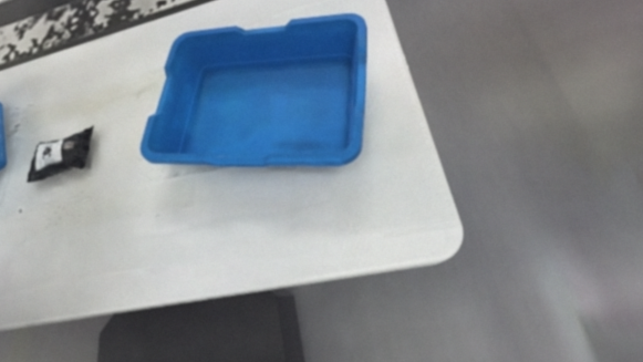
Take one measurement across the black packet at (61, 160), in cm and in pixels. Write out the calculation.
Actual size: about 6.2 cm
Endpoints: (56, 140), (65, 171)
Size in pixels = sqrt((65 - 56)^2 + (171 - 140)^2) = 32 px
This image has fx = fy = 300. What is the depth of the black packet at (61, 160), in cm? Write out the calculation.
Distance = focal length * actual size / size in pixels = 300 * 6.2 / 32 = 58.1 cm
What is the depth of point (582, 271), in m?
0.93
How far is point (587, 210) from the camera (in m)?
0.98
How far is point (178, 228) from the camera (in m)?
0.46
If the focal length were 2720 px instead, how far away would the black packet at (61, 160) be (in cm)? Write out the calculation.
Distance = focal length * actual size / size in pixels = 2720 * 6.2 / 32 = 527.0 cm
